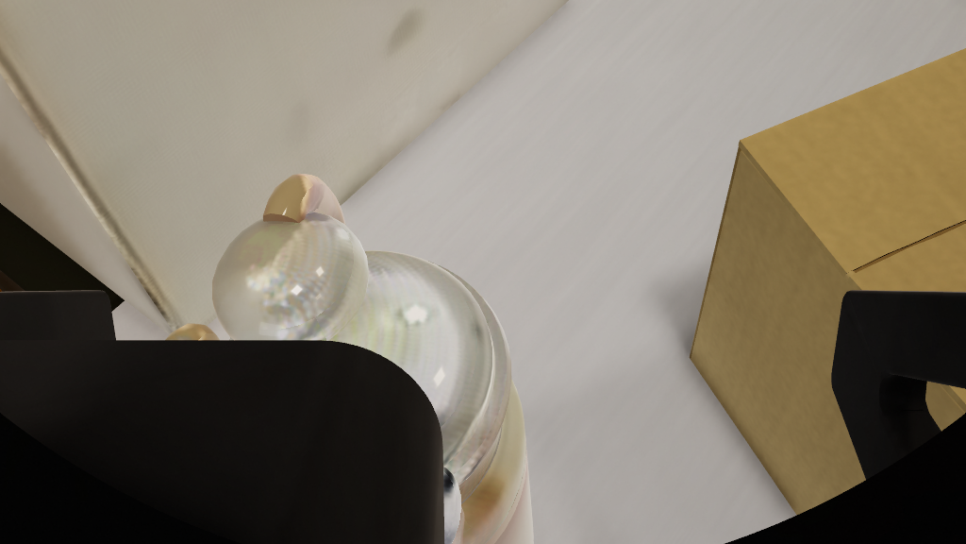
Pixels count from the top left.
Which way should I jog the tool to line it up with the surface at (259, 33), left or right?
Answer:
Left
Should the hand be moved left or right to match up with the surface at (782, 172)?
Answer:
Right
Should the jaws be shifted right to match up with the surface at (242, 173)? Reply YES or NO.
Answer:
NO
In gripper-forward terms, how far away is the surface at (782, 172) from the tips (cm)? A rough figure will do.
Answer:
14 centimetres
How much more must the gripper move forward for its fingers to be level with the surface at (242, 173) (cm)? A rough figure will do.
Answer:
24 centimetres
Estimate depth: the surface at (259, 33). (in cm) A rough figure will do.
Answer:
34 centimetres
need the TCP aimed at the surface at (259, 33), camera frame up or down?
Answer:
Up
